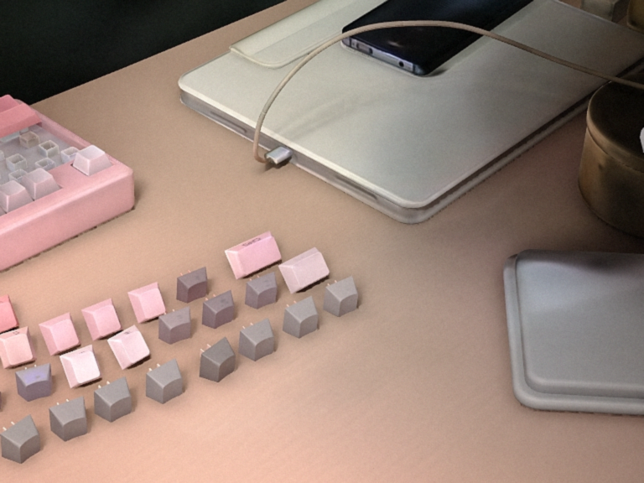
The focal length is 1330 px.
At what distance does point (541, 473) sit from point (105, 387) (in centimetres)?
22.4

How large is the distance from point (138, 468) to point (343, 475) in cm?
10.1

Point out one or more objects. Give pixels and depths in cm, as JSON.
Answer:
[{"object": "keycap", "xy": [342, 303], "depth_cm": 74.5}]

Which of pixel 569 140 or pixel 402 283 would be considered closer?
pixel 402 283

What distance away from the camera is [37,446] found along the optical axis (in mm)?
662

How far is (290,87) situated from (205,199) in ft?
0.405

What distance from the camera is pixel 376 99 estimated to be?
2.972 feet

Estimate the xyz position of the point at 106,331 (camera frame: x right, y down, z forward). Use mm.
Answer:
(-118, 49, 729)

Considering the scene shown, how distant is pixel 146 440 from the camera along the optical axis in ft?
2.209

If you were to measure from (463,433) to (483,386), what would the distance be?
38 mm

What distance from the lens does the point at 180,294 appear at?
756mm

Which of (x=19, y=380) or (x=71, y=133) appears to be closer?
(x=19, y=380)

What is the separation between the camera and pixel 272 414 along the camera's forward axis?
69.0cm

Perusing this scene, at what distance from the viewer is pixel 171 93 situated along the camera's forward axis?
939mm

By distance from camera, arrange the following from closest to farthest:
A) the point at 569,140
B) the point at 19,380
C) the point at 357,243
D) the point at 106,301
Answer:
the point at 19,380 < the point at 106,301 < the point at 357,243 < the point at 569,140

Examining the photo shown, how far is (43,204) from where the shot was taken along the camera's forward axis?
77.9 centimetres

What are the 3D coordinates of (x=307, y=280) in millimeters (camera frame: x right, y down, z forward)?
(-8, 22, 765)

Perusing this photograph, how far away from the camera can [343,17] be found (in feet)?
3.252
